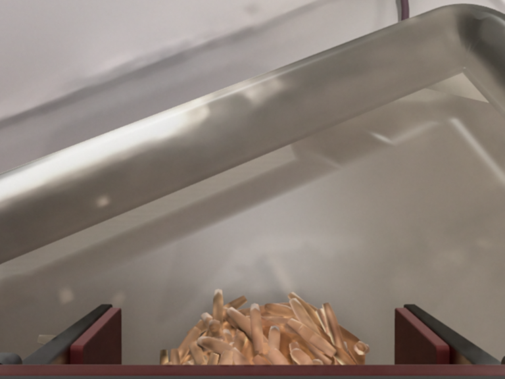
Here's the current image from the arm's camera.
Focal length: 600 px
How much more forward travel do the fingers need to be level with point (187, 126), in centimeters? 6.5 centimeters
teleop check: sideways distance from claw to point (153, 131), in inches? 1.6 inches left
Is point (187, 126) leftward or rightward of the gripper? left
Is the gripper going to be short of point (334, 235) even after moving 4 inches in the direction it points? no
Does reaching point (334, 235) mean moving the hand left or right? right
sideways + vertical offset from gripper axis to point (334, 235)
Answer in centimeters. 3.0 centimeters right, then 2.8 centimeters up
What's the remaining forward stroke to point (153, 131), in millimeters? 61 millimeters
